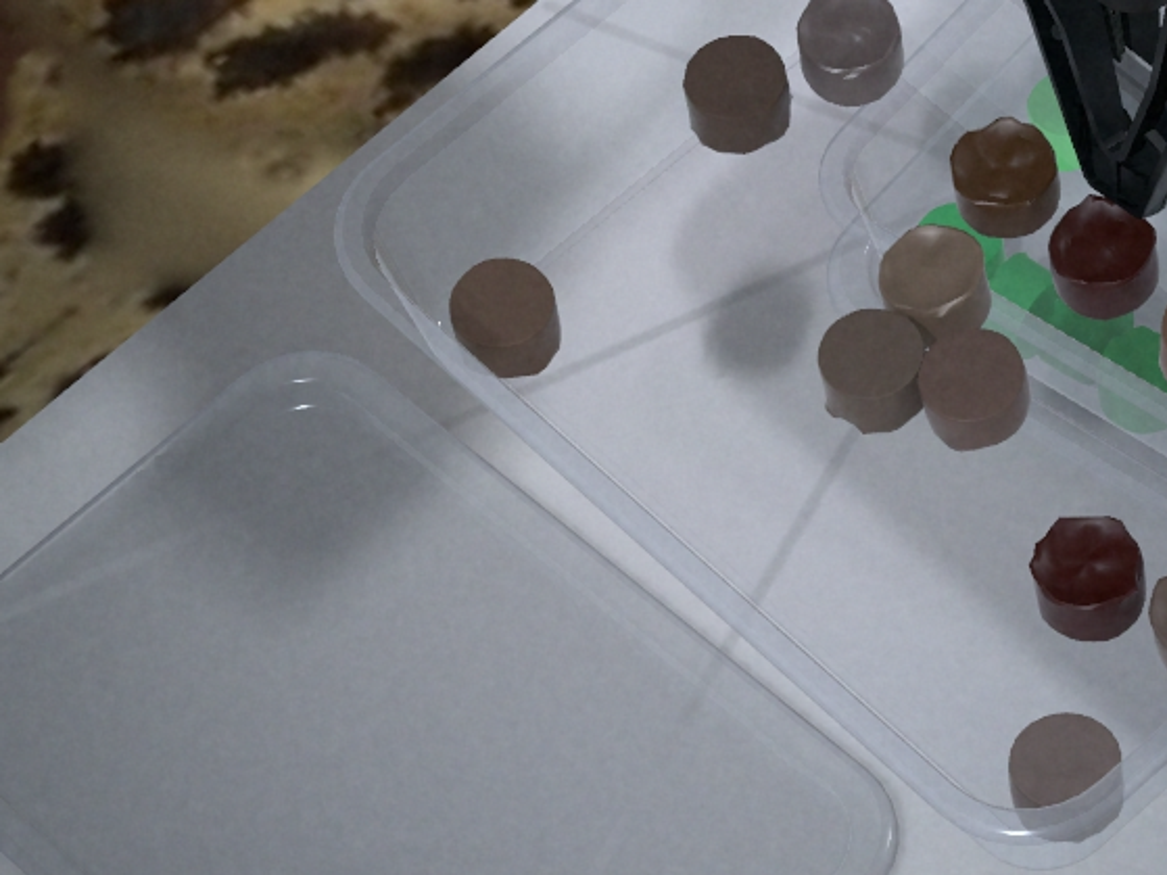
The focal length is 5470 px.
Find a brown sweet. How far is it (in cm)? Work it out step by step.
Position in the image: (869, 67)
Opposite edges: (800, 53), (903, 53)
Size in the image = 903 - 800 = 103 px
Actual size ~ 1.8 cm
Distance from the camera = focal length * actual size / size in the image = 5470 * 1.8 / 103 = 95.6 cm
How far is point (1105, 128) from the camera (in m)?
0.884
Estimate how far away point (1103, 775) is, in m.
0.839
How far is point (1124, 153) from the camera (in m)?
0.881
